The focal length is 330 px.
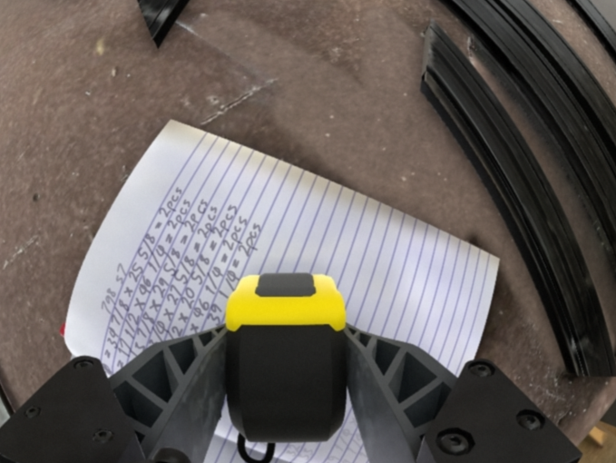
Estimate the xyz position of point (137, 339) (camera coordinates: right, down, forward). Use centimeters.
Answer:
(-8.0, 5.1, 13.4)

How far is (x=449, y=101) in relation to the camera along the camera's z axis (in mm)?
176

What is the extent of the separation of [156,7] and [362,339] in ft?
0.800

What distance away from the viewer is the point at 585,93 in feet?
0.619

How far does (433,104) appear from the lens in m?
0.187

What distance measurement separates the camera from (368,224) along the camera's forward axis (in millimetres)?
166

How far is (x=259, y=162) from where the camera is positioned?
0.554ft

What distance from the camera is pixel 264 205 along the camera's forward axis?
0.160 metres

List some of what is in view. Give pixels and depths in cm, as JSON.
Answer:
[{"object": "long black profile", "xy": [548, 106], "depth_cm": 18.2}, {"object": "black yellow tape measure", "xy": [298, 339], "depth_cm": 9.0}]

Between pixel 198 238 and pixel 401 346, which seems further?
pixel 198 238

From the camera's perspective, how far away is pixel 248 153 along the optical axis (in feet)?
0.557

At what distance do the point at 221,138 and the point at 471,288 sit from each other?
16.1 centimetres

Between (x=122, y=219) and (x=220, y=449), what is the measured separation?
130 mm

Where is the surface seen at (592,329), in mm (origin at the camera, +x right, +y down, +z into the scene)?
(202, 69, 162)

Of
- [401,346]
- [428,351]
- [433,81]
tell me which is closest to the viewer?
[401,346]

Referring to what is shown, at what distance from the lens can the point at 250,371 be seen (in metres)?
0.084

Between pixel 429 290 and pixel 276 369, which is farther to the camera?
pixel 429 290

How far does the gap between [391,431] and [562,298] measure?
187 mm
